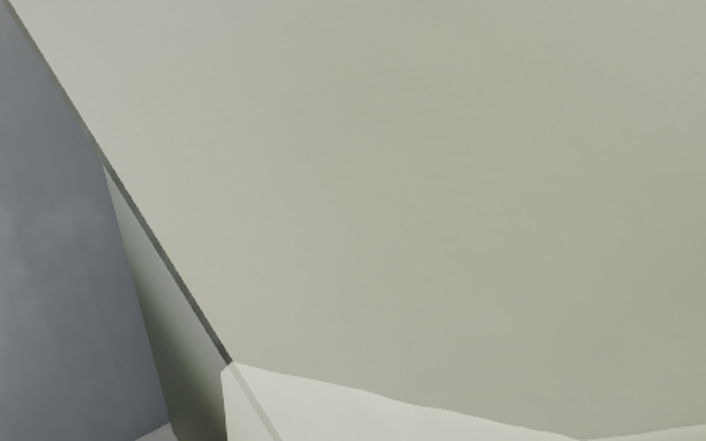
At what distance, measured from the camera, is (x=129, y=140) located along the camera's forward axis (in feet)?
1.094

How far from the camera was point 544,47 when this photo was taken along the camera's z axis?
0.346m

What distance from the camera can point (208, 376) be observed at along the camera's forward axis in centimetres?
48.5

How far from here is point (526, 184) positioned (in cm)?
32.5

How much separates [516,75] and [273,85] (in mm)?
54

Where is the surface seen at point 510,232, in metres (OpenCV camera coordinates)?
(0.033, 0.003, 0.318)

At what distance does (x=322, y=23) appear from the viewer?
351 mm

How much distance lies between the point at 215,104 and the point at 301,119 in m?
0.020

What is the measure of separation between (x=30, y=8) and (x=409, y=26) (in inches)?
3.45

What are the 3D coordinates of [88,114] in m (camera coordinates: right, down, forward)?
(-0.058, -0.023, 0.338)

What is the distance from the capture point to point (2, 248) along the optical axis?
52.8 centimetres

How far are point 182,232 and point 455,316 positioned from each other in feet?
0.197

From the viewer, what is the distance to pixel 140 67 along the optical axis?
34.5 cm

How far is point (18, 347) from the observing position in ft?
1.893

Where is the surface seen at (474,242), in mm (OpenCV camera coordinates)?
(25, 5, 317)

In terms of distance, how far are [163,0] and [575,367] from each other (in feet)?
0.430

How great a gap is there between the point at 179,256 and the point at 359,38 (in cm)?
7.0

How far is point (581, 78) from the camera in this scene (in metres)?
0.341
